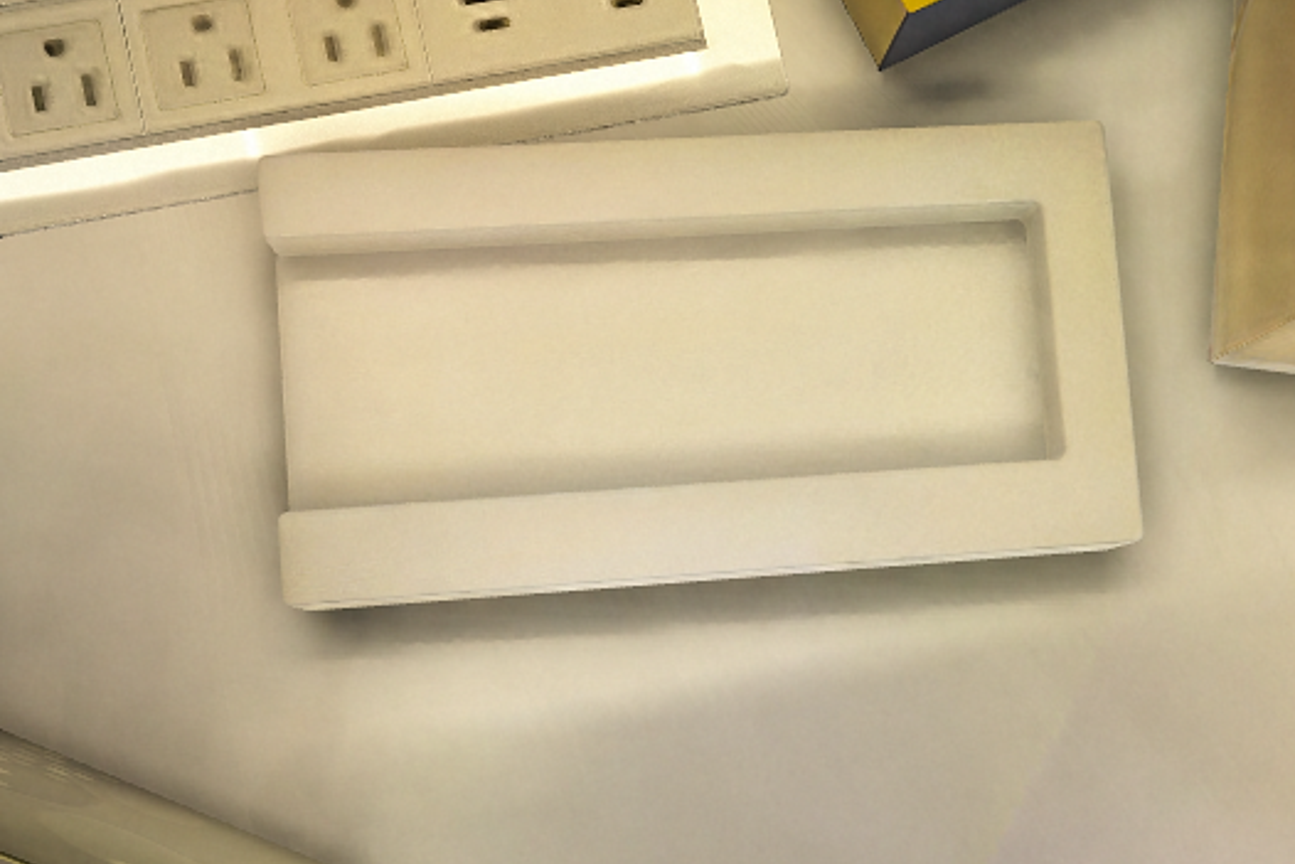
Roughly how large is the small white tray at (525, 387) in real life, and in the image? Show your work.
Actual size ≈ 22.0 cm
Edge pixels: (283, 383), (1125, 330)
Apparent size = √((1125 - 283)² + (383 - 330)²) = 844 px
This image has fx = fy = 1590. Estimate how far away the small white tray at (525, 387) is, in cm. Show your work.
Distance from the camera = focal length · actual size / apparent size = 1590 · 22.0 / 844 = 41.4 cm
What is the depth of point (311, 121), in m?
0.427
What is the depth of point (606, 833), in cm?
42.3
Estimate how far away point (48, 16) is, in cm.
42.0
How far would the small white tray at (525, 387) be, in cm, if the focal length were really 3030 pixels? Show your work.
Distance from the camera = focal length · actual size / apparent size = 3030 · 22.0 / 844 = 79.0 cm
